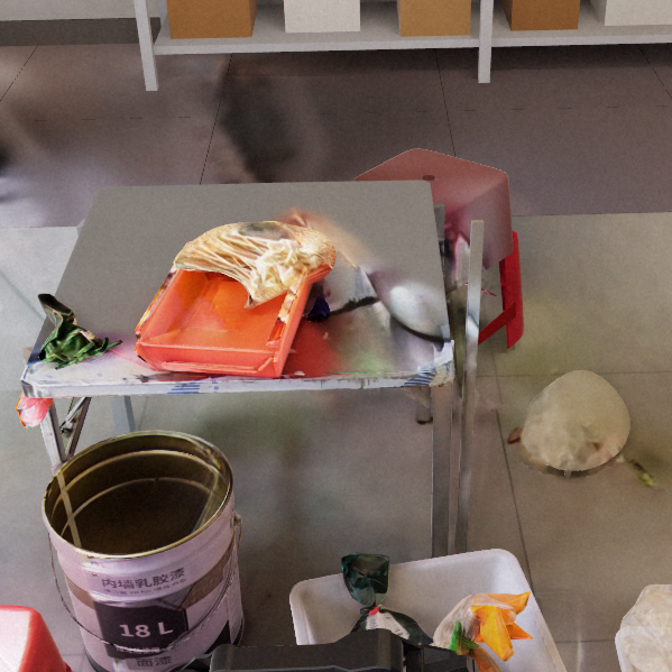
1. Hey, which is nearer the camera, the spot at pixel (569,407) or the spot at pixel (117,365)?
the spot at pixel (117,365)
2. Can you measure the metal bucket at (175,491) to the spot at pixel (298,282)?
1.6 feet
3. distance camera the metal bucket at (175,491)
6.5 feet
